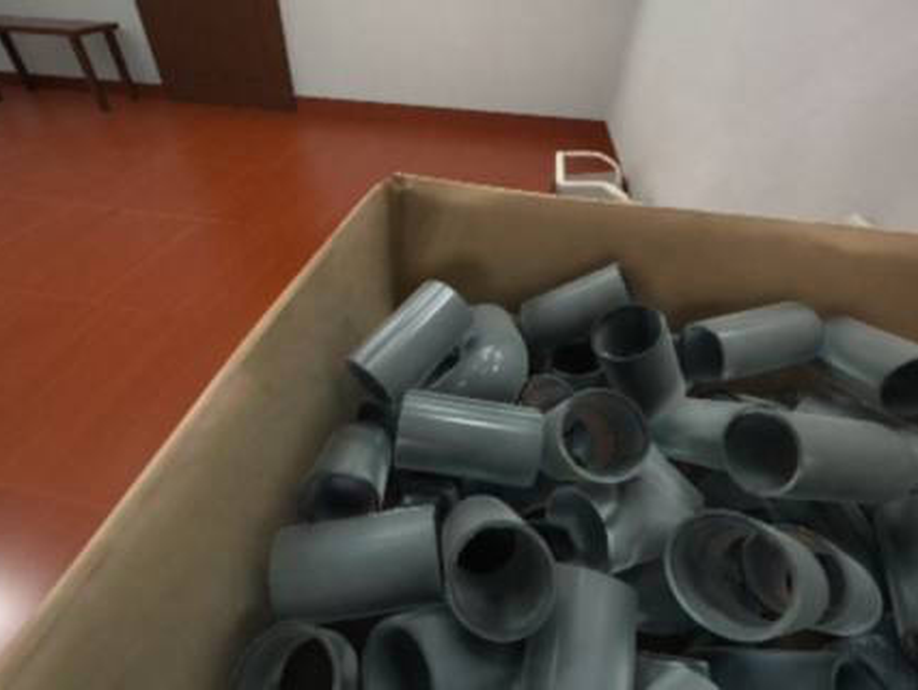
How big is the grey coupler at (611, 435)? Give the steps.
Real size ≈ 3.1 cm
Edges: (543, 435), (650, 435)
Apparent size = 650 - 543 = 107 px
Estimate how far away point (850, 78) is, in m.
0.709
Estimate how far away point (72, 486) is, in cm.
92.7
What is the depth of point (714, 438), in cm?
17.2
